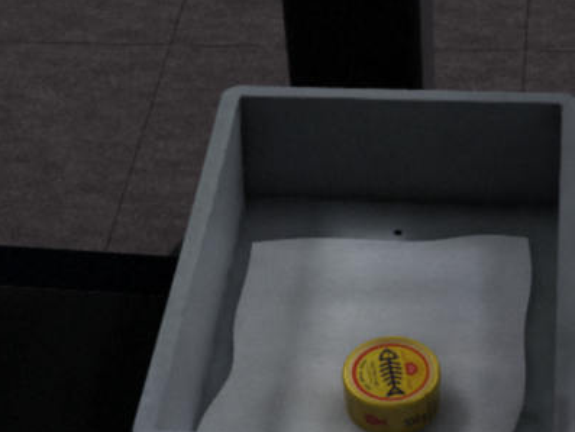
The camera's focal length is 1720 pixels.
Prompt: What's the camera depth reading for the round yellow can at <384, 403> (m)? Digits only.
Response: 1.26

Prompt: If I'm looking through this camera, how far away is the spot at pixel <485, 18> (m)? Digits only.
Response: 2.92

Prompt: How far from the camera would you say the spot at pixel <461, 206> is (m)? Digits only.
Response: 1.47

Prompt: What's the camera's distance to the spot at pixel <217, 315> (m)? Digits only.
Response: 1.40

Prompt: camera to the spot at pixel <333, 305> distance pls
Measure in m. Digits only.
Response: 1.39

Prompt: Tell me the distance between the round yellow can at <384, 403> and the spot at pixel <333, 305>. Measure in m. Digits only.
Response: 0.15

